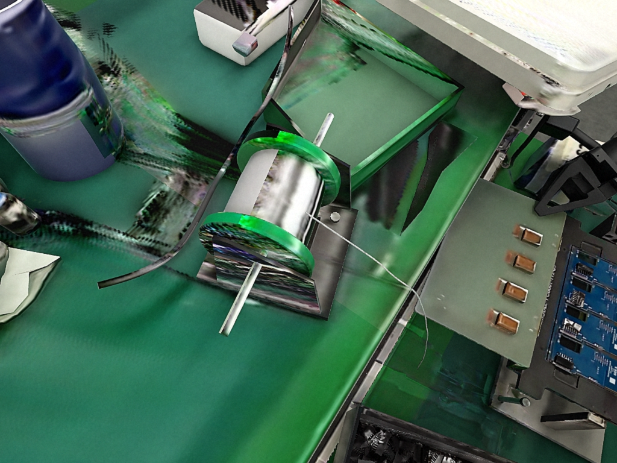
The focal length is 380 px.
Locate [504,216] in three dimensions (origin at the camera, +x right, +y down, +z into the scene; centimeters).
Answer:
(28.3, -2.1, 55.1)

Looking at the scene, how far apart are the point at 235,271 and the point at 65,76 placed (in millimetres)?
156

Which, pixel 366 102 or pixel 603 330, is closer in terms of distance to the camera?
pixel 366 102

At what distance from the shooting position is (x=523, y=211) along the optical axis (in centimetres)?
55.6

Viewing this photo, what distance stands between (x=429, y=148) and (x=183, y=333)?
23.1cm

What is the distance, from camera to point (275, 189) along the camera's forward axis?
20.6cm

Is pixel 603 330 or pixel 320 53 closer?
pixel 320 53

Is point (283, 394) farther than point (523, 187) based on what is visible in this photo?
No

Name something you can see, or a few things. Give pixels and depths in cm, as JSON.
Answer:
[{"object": "blue circuit board panel", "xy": [595, 354], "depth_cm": 48.2}, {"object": "solder wire reel", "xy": [291, 182], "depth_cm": 21.1}]

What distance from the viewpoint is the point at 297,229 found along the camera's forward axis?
20.7cm

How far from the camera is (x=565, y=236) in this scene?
564mm

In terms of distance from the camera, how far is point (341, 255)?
258 mm

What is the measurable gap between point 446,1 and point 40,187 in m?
0.337

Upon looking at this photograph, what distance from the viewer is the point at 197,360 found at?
0.748 ft

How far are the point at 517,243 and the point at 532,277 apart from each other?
5.1 cm

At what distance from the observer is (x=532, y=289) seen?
1.632 ft

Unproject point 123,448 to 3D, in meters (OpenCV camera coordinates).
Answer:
(-0.099, 0.117, 0.205)

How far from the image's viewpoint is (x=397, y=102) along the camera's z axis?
334 mm
